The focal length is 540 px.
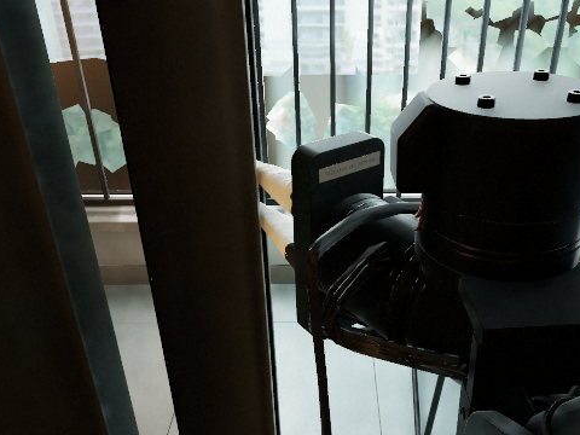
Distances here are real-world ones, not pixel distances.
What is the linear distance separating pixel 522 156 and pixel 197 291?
0.254 meters

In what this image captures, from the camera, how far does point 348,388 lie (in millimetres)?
1688

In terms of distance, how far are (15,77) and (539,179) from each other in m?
0.235

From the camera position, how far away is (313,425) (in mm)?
1568

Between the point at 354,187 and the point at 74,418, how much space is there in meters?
0.244

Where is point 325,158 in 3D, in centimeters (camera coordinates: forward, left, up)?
(25.1, -1.7, 2.7)

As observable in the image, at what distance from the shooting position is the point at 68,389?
1.150ft

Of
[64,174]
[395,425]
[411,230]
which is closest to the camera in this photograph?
[411,230]

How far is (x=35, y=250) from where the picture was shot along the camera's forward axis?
0.992 feet

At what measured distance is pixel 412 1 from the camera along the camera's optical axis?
1.767m

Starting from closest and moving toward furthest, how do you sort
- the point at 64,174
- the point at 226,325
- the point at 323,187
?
the point at 323,187 < the point at 64,174 < the point at 226,325

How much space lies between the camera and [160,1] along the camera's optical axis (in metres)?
0.279

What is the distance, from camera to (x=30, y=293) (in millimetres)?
316

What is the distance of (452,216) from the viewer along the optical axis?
17.3 cm

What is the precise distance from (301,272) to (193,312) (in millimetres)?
117

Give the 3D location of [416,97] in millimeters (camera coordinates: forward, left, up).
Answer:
(180, -42, 40)

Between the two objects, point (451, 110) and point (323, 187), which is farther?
point (323, 187)

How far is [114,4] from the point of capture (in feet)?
0.921

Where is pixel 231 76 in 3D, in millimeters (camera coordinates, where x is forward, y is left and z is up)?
(294, 31, 75)

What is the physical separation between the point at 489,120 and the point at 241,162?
0.611 ft

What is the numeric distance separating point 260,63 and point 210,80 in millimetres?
1667

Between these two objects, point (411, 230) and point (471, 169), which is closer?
point (471, 169)

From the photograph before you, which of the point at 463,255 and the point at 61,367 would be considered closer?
the point at 463,255
